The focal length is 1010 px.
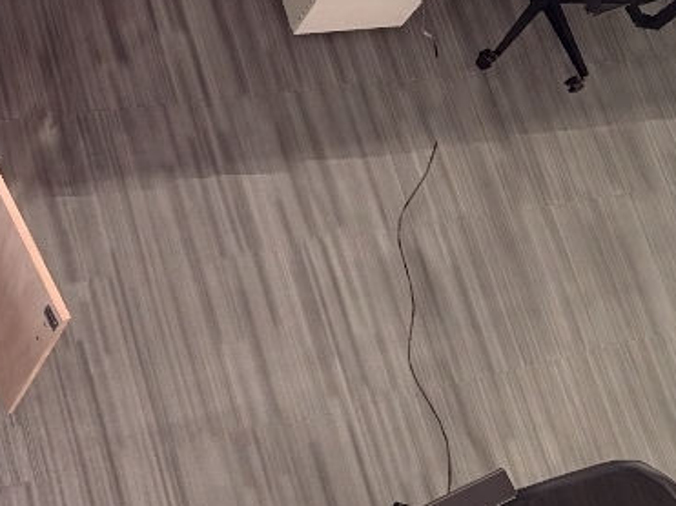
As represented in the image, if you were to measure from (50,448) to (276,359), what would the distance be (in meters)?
0.68

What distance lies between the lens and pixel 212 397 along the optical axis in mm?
2721

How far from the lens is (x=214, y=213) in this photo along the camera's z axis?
2.92 m

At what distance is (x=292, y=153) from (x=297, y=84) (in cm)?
24.6

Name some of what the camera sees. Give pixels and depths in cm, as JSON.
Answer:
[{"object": "cabinet door", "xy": [20, 286], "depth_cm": 188.9}]

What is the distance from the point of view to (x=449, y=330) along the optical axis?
311.3cm

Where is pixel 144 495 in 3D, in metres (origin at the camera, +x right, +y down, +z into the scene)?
(-0.496, 0.626, 2.551)

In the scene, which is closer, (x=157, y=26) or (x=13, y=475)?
(x=13, y=475)

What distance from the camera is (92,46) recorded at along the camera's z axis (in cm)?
294.5

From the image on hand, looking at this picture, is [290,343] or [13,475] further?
[290,343]

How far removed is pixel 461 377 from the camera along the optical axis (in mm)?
3073

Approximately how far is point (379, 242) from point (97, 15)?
108.6 cm

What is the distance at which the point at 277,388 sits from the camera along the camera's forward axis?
2811 millimetres

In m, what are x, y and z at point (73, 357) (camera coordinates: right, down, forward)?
(-0.692, 0.274, 2.600)

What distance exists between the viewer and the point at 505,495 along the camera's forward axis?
220.5cm

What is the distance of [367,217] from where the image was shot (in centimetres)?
313.3

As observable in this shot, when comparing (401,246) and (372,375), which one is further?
(401,246)

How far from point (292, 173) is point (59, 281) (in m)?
0.80
